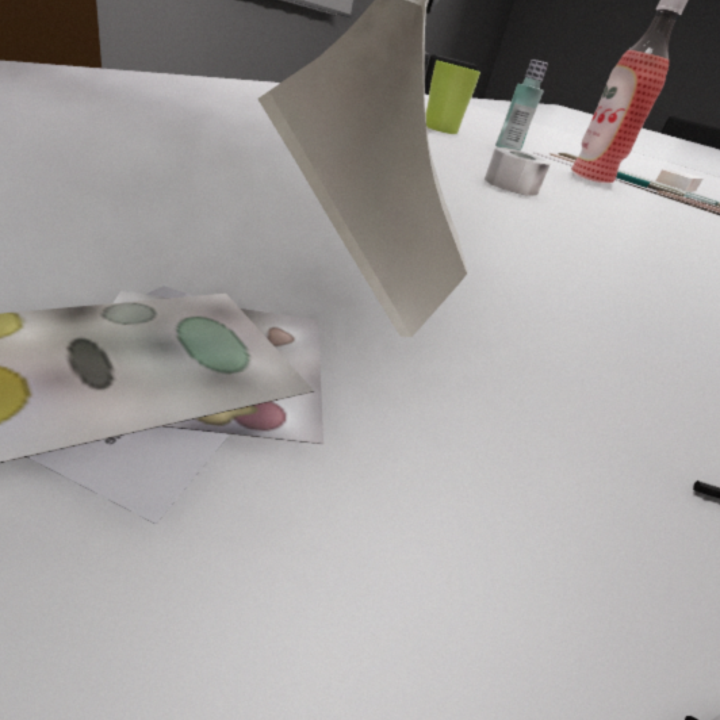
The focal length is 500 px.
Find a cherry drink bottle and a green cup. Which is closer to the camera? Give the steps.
Cherry drink bottle: pixel (615, 145), depth ≈ 69.4 cm
Green cup: pixel (452, 79), depth ≈ 77.2 cm
Compare the depths: 69.4 < 77.2
Closer: cherry drink bottle
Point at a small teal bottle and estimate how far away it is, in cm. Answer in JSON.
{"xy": [528, 98], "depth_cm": 74.7}
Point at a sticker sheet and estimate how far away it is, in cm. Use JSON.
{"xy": [15, 375], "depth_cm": 14.3}
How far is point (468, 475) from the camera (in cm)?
16.0
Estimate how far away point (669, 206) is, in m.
0.700
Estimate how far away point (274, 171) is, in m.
0.408
